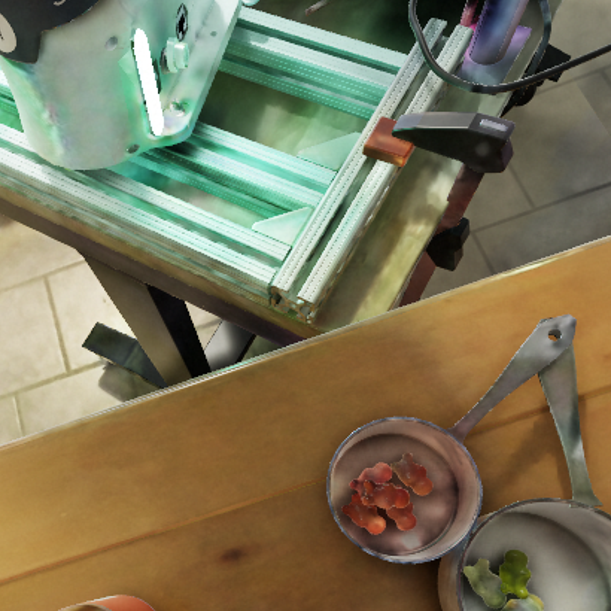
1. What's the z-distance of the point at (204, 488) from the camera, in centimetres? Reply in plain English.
The distance from the camera to the point at (204, 488) is 27.0 centimetres.
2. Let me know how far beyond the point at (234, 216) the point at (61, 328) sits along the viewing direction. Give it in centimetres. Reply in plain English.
Taking the point at (234, 216) as the reference, the point at (61, 328) is farther away by 78.6 centimetres.
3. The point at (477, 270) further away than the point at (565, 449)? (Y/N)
Y
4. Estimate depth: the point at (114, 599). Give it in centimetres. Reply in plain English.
The camera is separated from the point at (114, 599) by 21.0 centimetres.
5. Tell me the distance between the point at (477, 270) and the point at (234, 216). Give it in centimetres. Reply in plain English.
A string stretched from the point at (477, 270) to the point at (234, 216) would measure 100.5 centimetres.
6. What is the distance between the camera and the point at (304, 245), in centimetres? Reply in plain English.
The point at (304, 245) has a depth from the camera of 42.7 centimetres.
